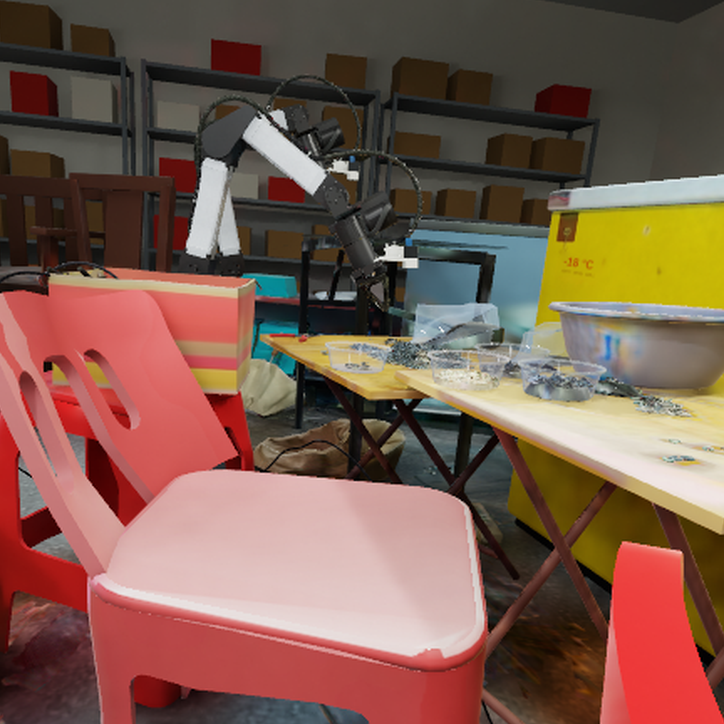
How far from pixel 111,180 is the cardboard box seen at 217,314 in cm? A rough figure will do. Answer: 199 centimeters or so.
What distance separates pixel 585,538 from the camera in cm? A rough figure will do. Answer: 144 centimeters from the camera.
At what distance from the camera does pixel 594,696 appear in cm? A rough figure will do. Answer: The camera is 104 centimeters from pixel 594,696.
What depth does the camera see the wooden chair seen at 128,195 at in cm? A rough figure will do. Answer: Roughly 271 centimeters from the viewpoint.
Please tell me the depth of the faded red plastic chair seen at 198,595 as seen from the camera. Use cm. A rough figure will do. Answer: Roughly 57 centimeters from the viewpoint.
